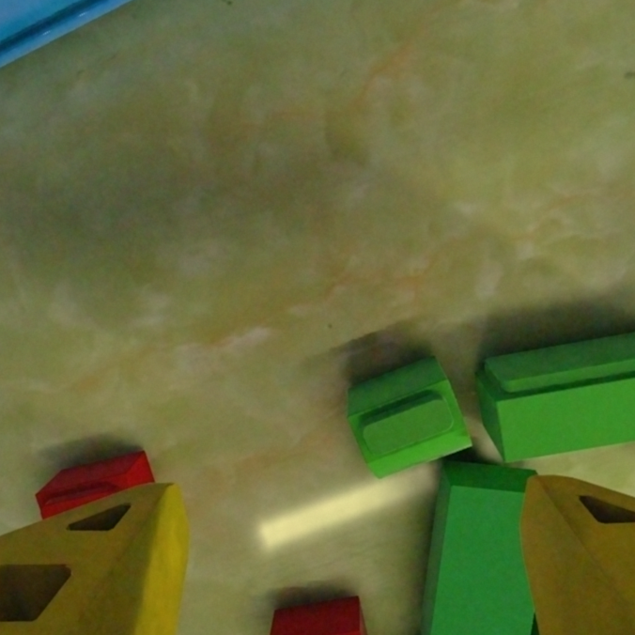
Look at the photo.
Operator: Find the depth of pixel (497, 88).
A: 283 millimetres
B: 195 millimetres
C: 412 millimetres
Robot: B
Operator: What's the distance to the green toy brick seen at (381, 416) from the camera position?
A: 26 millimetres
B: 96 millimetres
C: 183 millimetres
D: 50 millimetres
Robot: C
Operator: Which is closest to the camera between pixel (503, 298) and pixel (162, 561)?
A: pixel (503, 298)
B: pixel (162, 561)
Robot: B
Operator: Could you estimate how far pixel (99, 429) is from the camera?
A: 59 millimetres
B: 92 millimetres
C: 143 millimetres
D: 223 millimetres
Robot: D
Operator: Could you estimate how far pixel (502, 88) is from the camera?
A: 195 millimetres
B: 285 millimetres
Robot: A
